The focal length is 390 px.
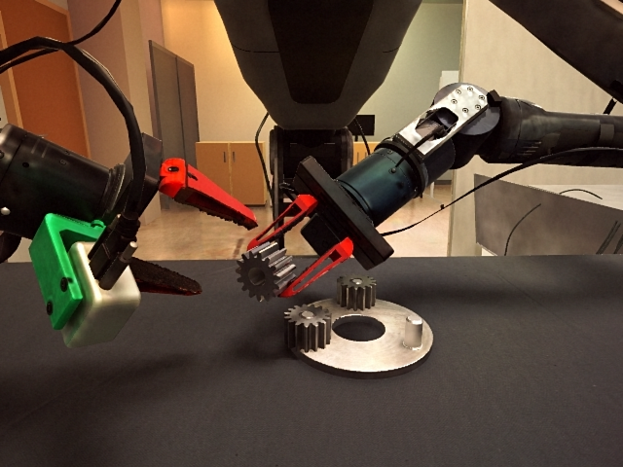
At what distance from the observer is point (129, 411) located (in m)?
0.275

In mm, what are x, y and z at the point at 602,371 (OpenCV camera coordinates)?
(239, 113, 320)

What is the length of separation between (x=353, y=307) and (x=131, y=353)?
0.214 meters

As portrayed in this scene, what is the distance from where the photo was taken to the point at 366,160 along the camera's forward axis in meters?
0.346

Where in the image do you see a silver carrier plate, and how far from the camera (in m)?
[389, 349], 0.336 m

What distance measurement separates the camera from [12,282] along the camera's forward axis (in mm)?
497

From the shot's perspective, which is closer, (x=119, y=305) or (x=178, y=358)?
(x=119, y=305)

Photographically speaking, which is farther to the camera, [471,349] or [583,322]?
[583,322]

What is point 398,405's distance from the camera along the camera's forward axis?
28.1 centimetres

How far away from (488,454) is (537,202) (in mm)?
1710

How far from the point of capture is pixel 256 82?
0.677m

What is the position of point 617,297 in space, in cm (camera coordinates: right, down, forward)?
(36.0, 7.5, 45.7)

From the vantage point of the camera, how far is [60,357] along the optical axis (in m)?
0.338

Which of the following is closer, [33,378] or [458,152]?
[33,378]

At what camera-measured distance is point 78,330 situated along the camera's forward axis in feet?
0.624

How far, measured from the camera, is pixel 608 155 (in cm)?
37.3

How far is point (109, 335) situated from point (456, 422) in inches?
8.93

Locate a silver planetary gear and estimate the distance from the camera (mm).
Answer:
(258, 277), 314 mm

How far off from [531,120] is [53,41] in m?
0.366
